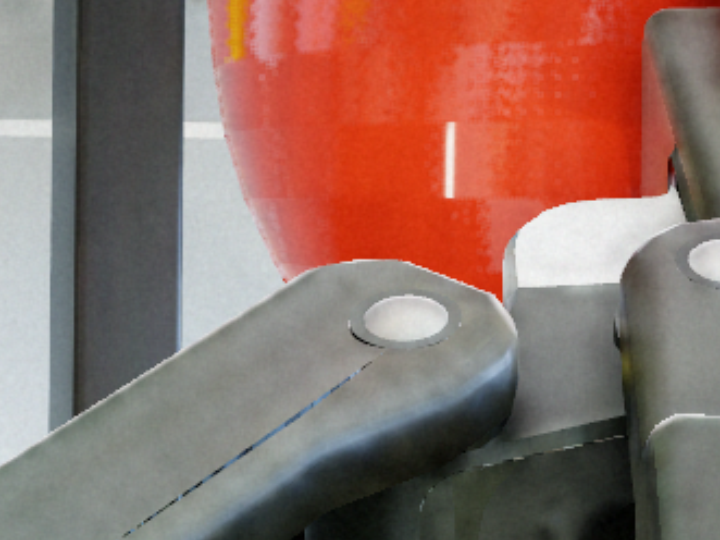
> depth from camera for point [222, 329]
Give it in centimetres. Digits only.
12.3
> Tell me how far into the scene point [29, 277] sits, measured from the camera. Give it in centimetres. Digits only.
54.6
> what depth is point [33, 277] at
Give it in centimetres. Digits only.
54.7
